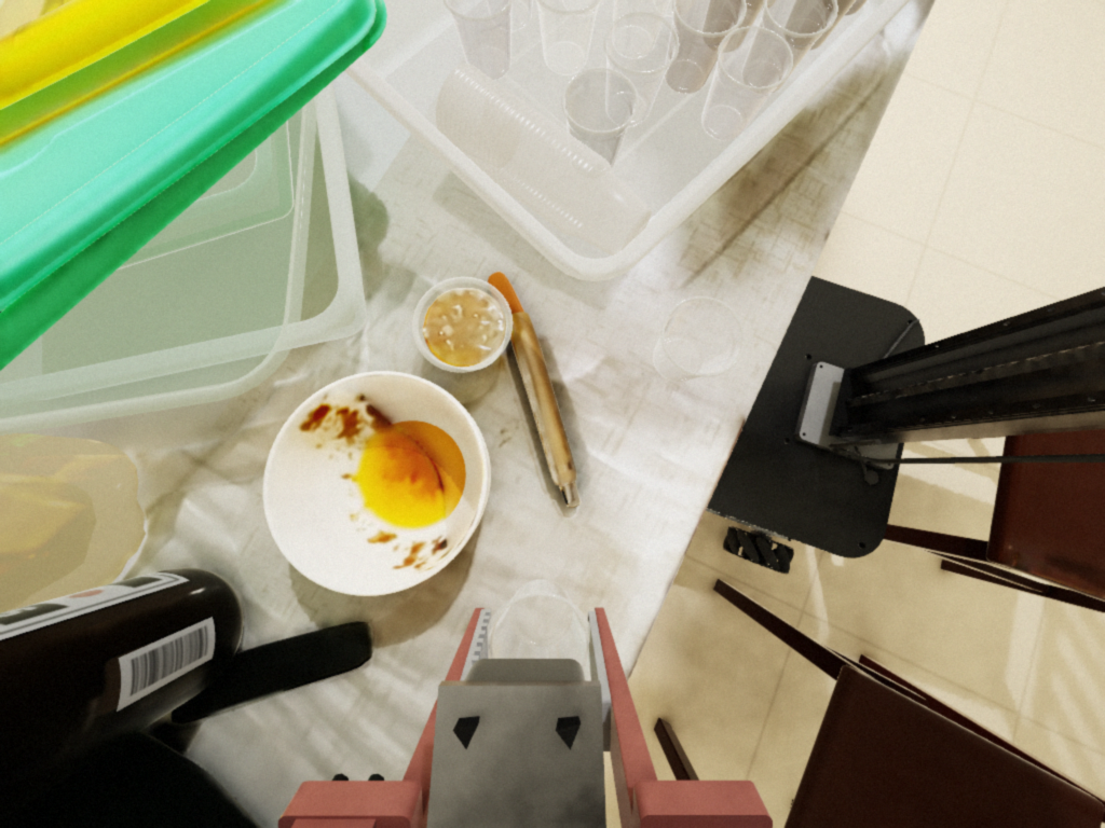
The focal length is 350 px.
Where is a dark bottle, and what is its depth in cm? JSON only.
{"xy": [55, 712], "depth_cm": 12.2}
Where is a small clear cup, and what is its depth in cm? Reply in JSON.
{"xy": [469, 336], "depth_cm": 20.0}
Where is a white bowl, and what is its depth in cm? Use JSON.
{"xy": [352, 445], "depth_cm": 19.9}
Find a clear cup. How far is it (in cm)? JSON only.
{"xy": [749, 57], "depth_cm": 22.1}
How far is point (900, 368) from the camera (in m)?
0.59
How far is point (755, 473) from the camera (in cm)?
69.6
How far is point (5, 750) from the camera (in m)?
0.11
